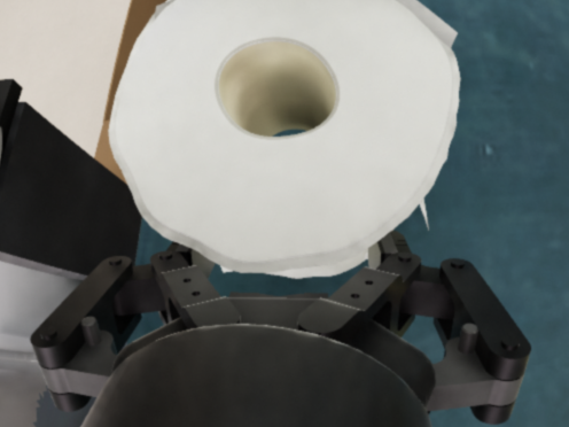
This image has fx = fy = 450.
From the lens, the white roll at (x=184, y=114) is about 6.1 inches away.
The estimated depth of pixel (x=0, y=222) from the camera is 13.9 inches.
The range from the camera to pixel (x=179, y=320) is 4.9 inches.
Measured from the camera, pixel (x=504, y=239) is 12.0 inches away.
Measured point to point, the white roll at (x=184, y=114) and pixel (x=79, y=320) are 3.1 inches apart.
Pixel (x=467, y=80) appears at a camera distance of 13.3 inches.
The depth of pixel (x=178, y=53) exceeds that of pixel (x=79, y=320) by 1.5 inches.
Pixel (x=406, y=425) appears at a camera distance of 2.6 inches.
